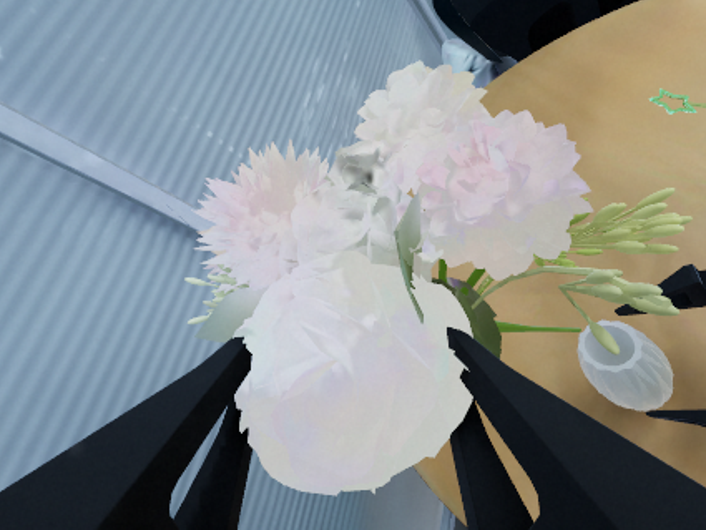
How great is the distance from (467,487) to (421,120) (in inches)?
4.22

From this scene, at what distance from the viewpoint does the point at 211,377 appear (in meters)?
0.075

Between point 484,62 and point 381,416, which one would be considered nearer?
point 381,416

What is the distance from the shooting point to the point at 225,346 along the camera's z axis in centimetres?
9.0

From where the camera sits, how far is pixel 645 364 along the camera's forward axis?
29.8 centimetres

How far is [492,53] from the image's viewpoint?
0.866 m

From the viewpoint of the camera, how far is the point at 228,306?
129 mm

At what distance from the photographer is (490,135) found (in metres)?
0.091

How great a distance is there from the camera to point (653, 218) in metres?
0.074

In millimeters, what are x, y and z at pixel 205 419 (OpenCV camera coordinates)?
(-30, 31, 70)

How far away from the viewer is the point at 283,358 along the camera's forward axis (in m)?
0.090

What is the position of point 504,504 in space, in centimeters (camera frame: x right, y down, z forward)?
(3.8, 6.0, 8.7)

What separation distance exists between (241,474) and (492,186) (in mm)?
100

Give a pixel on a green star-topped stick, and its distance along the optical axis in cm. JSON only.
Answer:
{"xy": [680, 97], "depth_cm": 39.2}

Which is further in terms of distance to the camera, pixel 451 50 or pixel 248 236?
pixel 451 50

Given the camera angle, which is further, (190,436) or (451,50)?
(451,50)

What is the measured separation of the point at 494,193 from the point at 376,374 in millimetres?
54

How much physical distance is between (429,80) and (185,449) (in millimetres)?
115
